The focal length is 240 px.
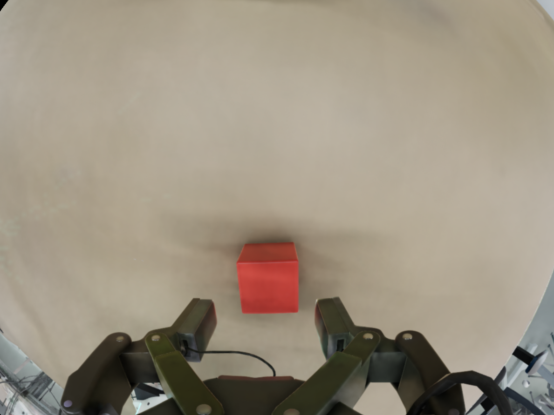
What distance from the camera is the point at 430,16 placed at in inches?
7.25

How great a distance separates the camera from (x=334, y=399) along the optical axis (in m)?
0.057

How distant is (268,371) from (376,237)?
21.7 cm

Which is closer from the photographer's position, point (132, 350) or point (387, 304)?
point (132, 350)

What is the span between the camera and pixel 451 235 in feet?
0.751

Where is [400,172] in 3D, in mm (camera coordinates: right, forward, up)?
(124, 218, 36)

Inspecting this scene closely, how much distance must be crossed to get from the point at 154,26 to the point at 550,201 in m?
0.649

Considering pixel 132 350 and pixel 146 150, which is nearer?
pixel 132 350

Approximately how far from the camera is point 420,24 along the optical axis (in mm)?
188

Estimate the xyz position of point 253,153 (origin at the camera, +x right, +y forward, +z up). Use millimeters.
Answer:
(-22, 217, 50)

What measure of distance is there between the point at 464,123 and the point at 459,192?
82mm

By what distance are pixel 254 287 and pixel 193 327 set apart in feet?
0.255

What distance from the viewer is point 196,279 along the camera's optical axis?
0.238 meters

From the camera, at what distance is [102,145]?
0.704 feet

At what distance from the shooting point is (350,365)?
0.229 ft

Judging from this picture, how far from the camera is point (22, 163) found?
0.215 meters

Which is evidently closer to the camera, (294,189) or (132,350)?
(132,350)
